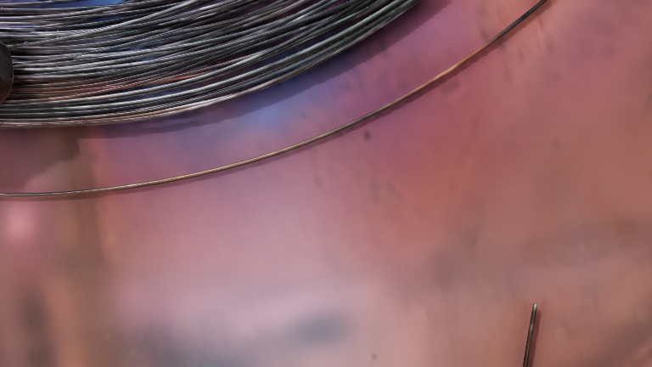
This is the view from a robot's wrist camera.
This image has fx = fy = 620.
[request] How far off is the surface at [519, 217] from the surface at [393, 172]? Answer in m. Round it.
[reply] approx. 0.06 metres
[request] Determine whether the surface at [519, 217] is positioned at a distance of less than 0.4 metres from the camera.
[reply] yes
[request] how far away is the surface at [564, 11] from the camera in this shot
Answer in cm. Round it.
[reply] approx. 27 centimetres
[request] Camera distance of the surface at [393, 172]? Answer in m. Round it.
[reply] approx. 0.26 metres
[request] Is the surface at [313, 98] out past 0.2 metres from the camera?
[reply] yes
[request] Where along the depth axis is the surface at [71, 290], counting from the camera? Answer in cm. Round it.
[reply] approx. 26 centimetres
